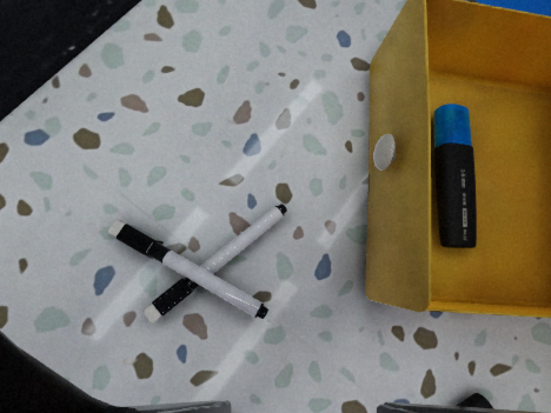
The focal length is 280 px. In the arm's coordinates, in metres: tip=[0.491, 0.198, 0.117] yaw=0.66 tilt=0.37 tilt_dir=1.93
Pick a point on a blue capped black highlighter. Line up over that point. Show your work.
Blue capped black highlighter: pixel (458, 160)
Going straight down, the gripper lands at: (275, 327)
Offset right in the image ~ 0.128 m
Offset up in the image ~ 0.115 m
Image right, in the arm's axes = (cos(yaw), sin(yaw)) = (cos(0.66), sin(0.66)) = (0.790, 0.613)
Image up, in the arm's axes = (-sin(yaw), cos(yaw)) = (-0.613, 0.790)
Move = offset right * image right + offset up * image up = 0.128 * (0.790, 0.613) + 0.115 * (-0.613, 0.790) = (0.031, 0.169) m
Target = tip + move = (0.491, 0.198) + (0.031, 0.169) = (0.522, 0.367) m
Distance to move = sqrt(0.031**2 + 0.169**2) = 0.172 m
Already lined up (within 0.02 m)? 0.172 >= 0.02, so no
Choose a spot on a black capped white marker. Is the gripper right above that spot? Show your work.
Black capped white marker: pixel (185, 267)
Going straight down, the gripper lands at: (275, 327)
Offset right in the image ~ -0.057 m
Offset up in the image ~ 0.039 m
Image right, in the arm's axes = (cos(yaw), sin(yaw)) = (cos(0.66), sin(0.66)) = (0.790, 0.613)
Image up, in the arm's axes = (-sin(yaw), cos(yaw)) = (-0.613, 0.790)
Move = offset right * image right + offset up * image up = -0.057 * (0.790, 0.613) + 0.039 * (-0.613, 0.790) = (-0.069, -0.004) m
Target = tip + move = (0.491, 0.198) + (-0.069, -0.004) = (0.422, 0.194) m
Distance to move = sqrt((-0.069)**2 + (-0.004)**2) = 0.069 m
Lined up (within 0.02 m)? 0.069 >= 0.02, so no
